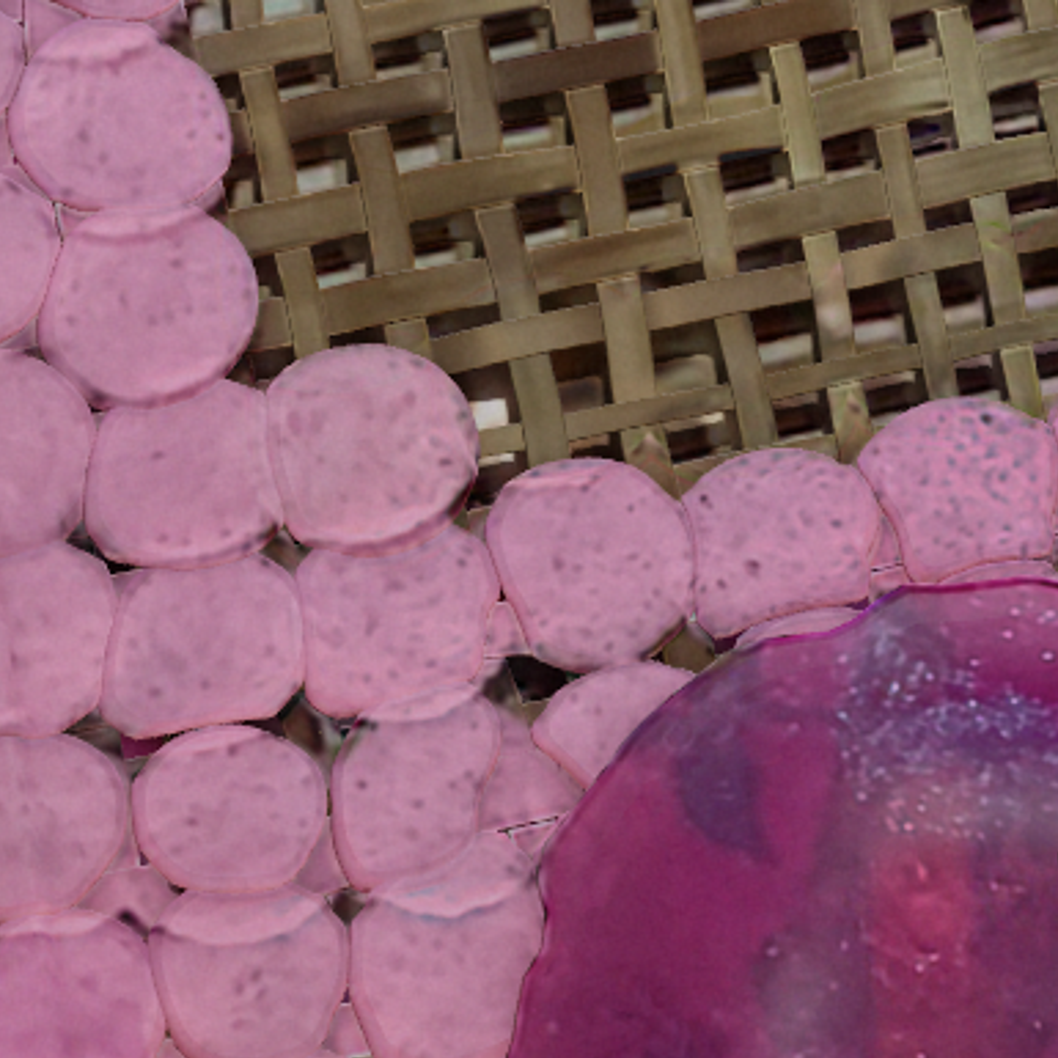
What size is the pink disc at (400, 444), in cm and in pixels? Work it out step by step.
Real span ≈ 7.6 cm
Opposite edges: (272, 466), (478, 432)
Span in the image = √((478 − 272)² + (466 − 432)²) = 209 px
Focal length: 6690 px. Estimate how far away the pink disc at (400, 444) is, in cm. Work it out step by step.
Distance = focal length × real span ÷ span in the image = 6690 × 7.6 ÷ 209 = 243.3 cm
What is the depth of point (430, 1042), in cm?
235.4
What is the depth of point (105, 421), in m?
2.429
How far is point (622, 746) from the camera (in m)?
2.376
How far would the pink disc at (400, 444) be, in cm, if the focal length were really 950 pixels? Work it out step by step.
Distance = focal length × real span ÷ span in the image = 950 × 7.6 ÷ 209 = 34.5 cm
